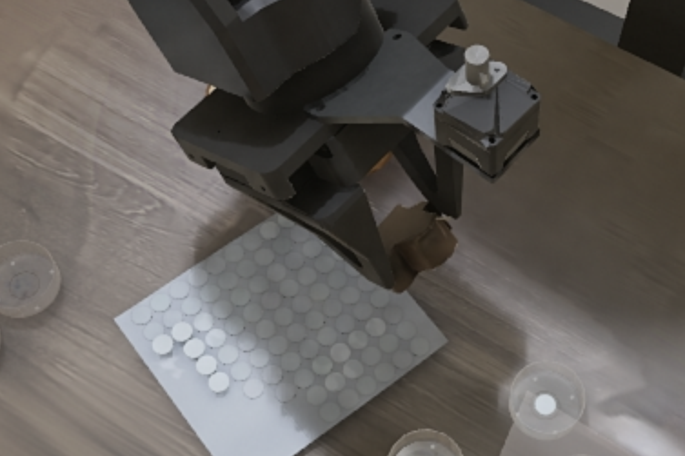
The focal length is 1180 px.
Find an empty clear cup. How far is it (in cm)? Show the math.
Position in the image: (13, 280)
Edge pixels: (1, 245), (36, 314)
Span in the image = √((36 - 1)² + (314 - 245)²) = 77 px
Actual span ≈ 4.0 cm
Distance from the camera = focal length × actual span / span in the image = 1180 × 4.0 / 77 = 61.3 cm
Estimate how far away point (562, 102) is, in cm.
67.0
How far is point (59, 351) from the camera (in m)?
0.58
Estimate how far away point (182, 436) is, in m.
0.57
